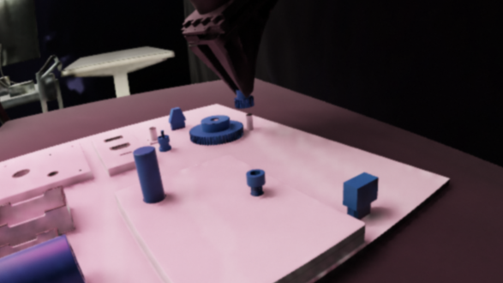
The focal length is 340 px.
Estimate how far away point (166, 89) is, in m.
0.716
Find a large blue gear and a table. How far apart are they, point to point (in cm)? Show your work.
Large blue gear: at (210, 128), depth ≈ 36.1 cm
Table: at (89, 67), depth ≈ 130.3 cm
Gap across the image ≈ 89.3 cm
Depth gap = 130.3 − 36.1 = 94.2 cm
Distance = √(gap across the image² + depth gap²) = √(89.3² + 94.2²) = 129.8 cm
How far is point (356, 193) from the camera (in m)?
0.199
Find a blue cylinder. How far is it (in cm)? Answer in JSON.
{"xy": [149, 180], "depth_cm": 20.7}
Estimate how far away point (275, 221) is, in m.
0.191
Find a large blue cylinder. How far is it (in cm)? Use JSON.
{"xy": [54, 259], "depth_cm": 12.7}
